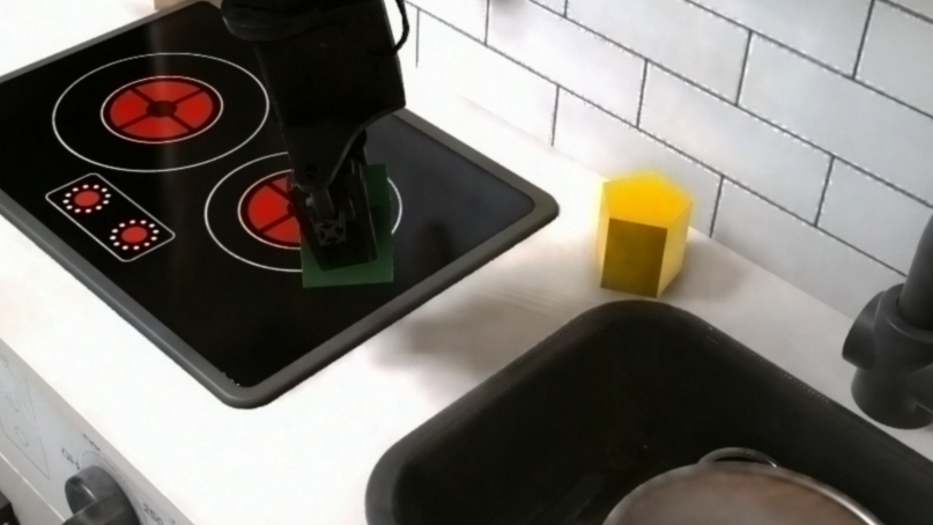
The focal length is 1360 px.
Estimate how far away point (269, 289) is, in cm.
58.7
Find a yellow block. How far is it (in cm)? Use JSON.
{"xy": [630, 228], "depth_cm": 57.6}
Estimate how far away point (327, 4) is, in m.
0.458
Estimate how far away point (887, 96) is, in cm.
52.6
